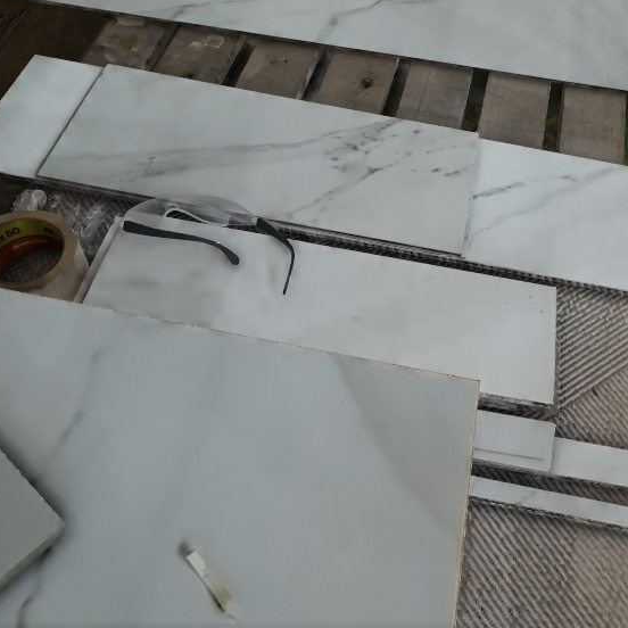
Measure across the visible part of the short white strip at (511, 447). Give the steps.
Real size ≈ 5.2 cm
Edge pixels: (508, 469), (517, 416)
Size in pixels = √((517 - 508)² + (469 - 416)²) = 54 px
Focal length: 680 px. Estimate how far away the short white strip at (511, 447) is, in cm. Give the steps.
Distance from the camera = focal length · real size / size in pixels = 680 · 5.2 / 54 = 65.5 cm
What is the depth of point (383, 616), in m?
0.306
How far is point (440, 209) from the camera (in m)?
0.787
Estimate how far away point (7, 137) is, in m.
0.791
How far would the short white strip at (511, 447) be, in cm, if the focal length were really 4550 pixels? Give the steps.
Distance from the camera = focal length · real size / size in pixels = 4550 · 5.2 / 54 = 438.1 cm
